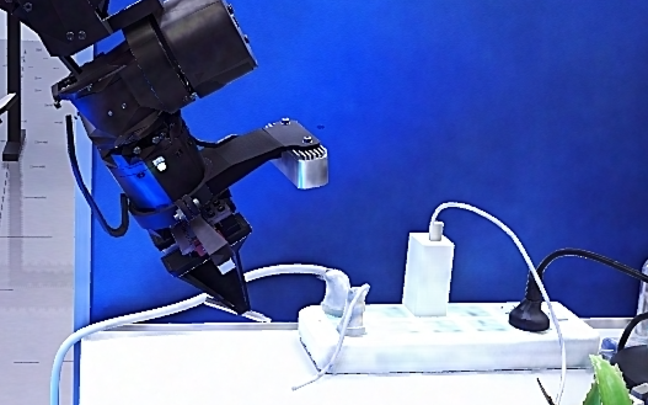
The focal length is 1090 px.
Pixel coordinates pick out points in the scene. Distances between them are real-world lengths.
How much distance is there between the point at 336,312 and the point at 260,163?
0.287 m

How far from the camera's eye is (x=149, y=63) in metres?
0.665

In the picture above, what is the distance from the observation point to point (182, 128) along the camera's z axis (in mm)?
706

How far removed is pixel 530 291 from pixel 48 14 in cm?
50.8

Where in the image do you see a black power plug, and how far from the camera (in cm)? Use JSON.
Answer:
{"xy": [531, 308], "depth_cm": 96.7}

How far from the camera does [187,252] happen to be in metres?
0.696

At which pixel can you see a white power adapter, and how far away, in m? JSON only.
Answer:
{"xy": [422, 256], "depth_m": 0.975}

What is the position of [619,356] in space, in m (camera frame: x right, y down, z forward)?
(0.261, 0.136, 0.946)

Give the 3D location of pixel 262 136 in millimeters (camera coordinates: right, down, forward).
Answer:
(-42, -45, 748)

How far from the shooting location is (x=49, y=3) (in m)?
0.647

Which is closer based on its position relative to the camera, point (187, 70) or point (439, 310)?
point (187, 70)

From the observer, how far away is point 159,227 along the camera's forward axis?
2.321ft

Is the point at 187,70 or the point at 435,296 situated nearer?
the point at 187,70

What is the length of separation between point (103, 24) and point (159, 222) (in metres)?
0.130

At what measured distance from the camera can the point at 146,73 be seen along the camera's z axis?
66.5cm

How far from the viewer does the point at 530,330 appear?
961 mm

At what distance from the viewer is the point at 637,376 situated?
2.956 ft

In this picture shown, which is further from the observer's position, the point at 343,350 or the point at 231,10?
the point at 343,350

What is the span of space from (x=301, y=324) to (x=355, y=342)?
0.260 ft
